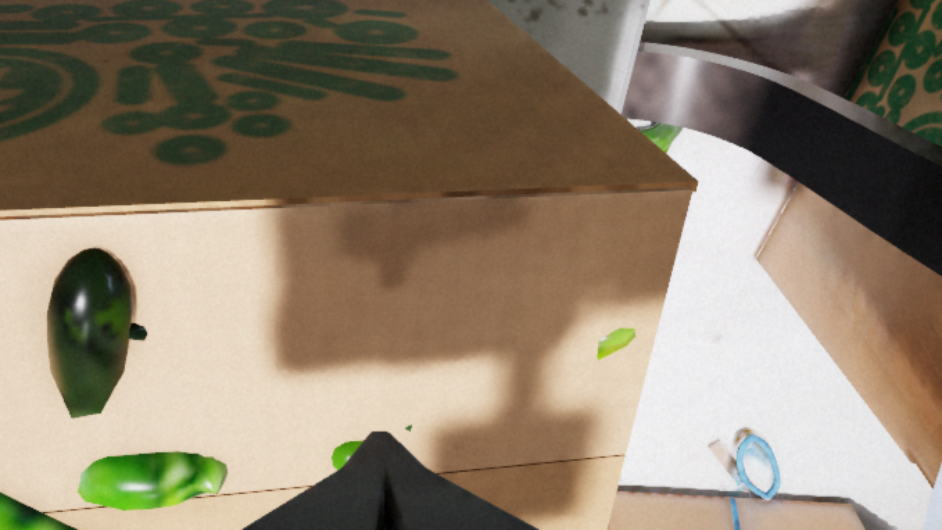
Estimate the straight-line distance from the gripper tips to the spot at x=877, y=211.
12.3 inches

Before grasping the spot at x=511, y=382, does the gripper need to go left? (yes/no)
no

How far past the fingertips, in the pointing direction, is the spot at x=511, y=382?
1.6 inches

